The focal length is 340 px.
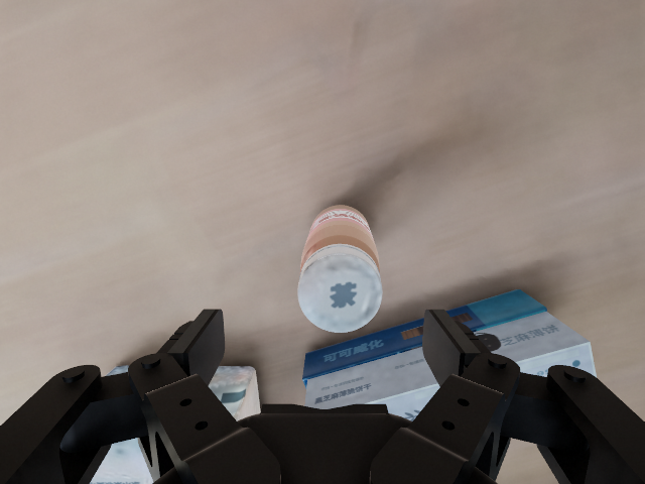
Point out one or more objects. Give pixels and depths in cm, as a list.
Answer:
- blue cookie box (323, 361): 31.3 cm

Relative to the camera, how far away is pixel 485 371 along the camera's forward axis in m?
0.095

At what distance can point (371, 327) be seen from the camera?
330mm

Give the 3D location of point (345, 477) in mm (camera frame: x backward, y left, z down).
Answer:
(-64, -4, 44)

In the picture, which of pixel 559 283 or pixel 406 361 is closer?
pixel 406 361

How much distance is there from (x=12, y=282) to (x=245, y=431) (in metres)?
0.390

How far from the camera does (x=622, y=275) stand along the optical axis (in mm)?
312

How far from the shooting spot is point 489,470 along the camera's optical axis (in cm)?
7.9

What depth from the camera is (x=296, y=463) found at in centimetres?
6.7

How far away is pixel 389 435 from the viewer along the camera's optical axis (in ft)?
0.243

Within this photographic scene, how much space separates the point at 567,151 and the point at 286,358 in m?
0.316

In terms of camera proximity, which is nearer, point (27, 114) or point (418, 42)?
point (418, 42)

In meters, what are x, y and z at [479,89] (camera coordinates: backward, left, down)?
(-0.279, -0.129, -0.125)

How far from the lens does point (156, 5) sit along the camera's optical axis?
0.271m

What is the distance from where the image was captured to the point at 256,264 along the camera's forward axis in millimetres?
319

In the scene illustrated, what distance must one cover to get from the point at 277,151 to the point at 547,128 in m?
0.228

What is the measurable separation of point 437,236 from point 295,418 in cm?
25.9

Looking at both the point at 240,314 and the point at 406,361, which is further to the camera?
the point at 240,314
